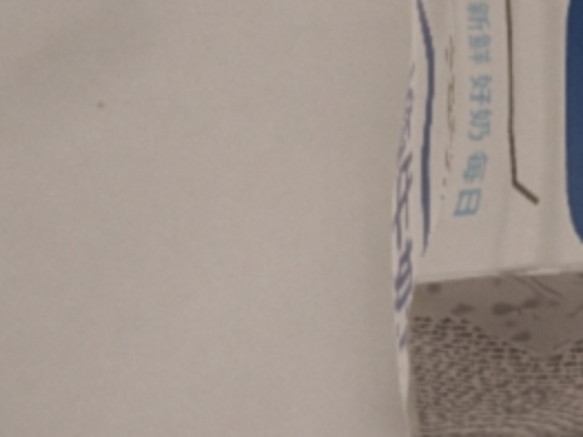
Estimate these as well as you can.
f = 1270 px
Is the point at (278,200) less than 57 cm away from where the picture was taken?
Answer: Yes
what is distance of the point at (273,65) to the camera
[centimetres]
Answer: Approx. 28.9 cm
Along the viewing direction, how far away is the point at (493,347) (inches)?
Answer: Approx. 7.1 in
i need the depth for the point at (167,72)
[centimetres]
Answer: Approx. 29.2 cm
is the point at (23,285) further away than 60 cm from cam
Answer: No
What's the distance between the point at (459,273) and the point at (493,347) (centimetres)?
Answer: Approx. 2.8 cm
